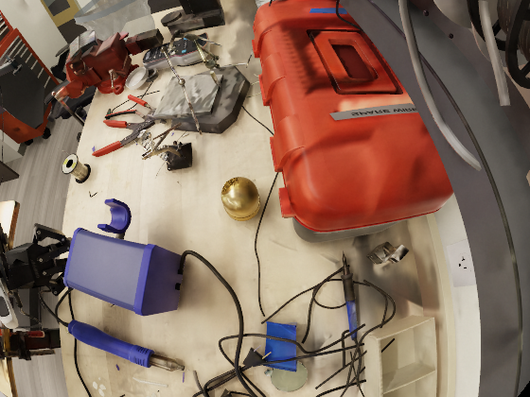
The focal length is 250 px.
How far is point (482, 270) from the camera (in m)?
0.098
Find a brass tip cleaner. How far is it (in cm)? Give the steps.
Location: (247, 203)
Endpoints: (223, 204), (258, 193)
Size in the image = √((258 - 223)² + (204 - 193)²) = 37 px
Actual size ≈ 6.0 cm
Depth = focal length × actual size / size in the image = 250 × 6.0 / 37 = 40.5 cm
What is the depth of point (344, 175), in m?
0.221
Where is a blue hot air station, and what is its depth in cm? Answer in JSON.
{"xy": [137, 276], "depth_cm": 27.9}
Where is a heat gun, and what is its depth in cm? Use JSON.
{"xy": [124, 352], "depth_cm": 31.6}
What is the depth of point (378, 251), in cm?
34.4
